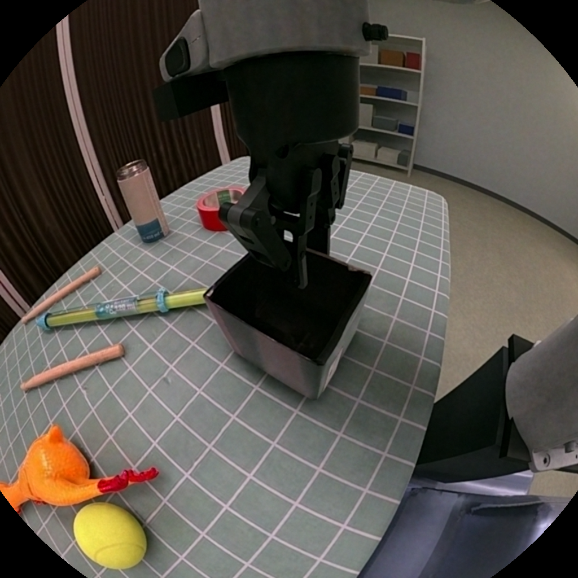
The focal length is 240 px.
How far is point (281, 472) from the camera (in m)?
0.17
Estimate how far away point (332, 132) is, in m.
0.10
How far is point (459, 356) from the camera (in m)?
0.96
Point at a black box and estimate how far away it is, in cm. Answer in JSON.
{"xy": [262, 318], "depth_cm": 28.9}
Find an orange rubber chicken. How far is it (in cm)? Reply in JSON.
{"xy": [114, 485], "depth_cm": 10.6}
